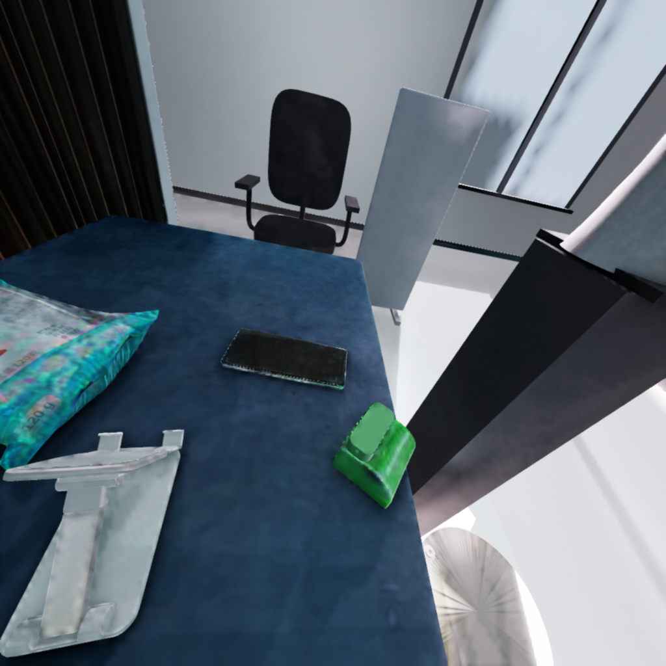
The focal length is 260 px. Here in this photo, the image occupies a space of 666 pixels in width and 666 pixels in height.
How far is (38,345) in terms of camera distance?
22.8 centimetres

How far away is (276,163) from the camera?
154.0cm

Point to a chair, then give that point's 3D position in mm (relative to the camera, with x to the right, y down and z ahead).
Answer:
(298,179), at (-211, -948, 1586)

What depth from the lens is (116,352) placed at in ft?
0.859

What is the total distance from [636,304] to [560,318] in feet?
0.184

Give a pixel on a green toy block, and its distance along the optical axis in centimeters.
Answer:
(383, 455), 23.9 centimeters

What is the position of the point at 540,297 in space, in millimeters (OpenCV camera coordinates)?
(255, -43, 314)

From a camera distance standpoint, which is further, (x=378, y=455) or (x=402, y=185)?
(x=402, y=185)

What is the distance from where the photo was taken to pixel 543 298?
1.019 feet

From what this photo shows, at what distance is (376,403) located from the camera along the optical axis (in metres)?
0.265

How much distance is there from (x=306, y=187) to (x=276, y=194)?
191 mm

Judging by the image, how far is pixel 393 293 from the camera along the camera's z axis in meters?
1.845

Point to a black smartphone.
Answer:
[260, 353]

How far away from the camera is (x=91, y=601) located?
0.159 metres

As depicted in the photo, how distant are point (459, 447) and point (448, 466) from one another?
5.9 centimetres

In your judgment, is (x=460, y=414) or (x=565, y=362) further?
(x=460, y=414)

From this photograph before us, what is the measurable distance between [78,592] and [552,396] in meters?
0.463

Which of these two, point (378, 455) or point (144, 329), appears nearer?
point (378, 455)

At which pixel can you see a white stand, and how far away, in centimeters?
(103, 505), 16.2 centimeters

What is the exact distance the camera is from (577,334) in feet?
0.866

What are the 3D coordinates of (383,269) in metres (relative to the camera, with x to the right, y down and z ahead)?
(0.340, -0.428, 1.730)
